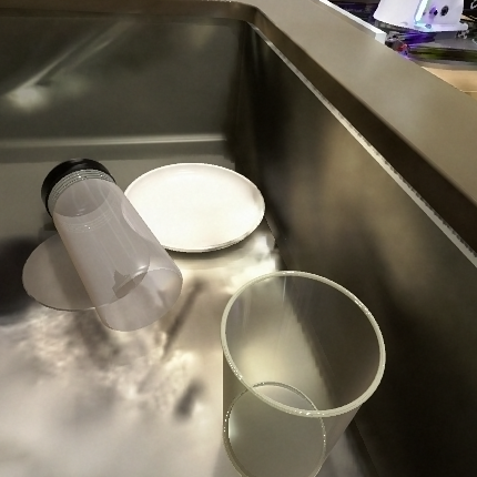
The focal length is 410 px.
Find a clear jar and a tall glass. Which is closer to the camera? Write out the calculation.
Clear jar: pixel (117, 255), depth ~ 30.8 cm
Tall glass: pixel (321, 356), depth ~ 27.4 cm
Depths: 27.4 < 30.8
Answer: tall glass
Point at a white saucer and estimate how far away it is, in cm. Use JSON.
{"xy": [174, 193], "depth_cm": 48.2}
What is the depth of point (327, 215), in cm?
32.2
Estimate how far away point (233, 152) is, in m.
0.582
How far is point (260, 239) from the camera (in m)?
0.439
